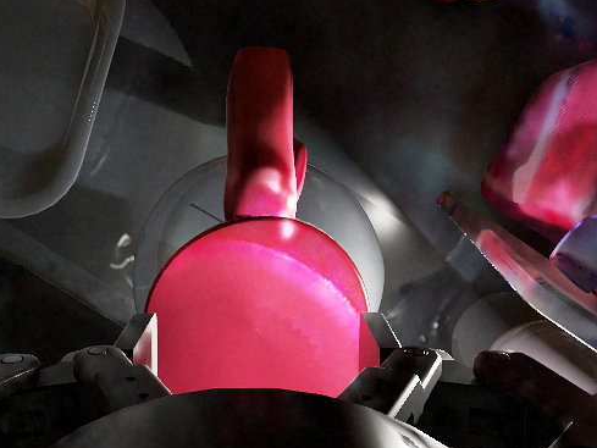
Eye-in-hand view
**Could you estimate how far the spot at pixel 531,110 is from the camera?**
31.2 centimeters

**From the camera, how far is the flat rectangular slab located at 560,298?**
18.2 centimeters

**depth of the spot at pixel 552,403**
12.2 centimeters

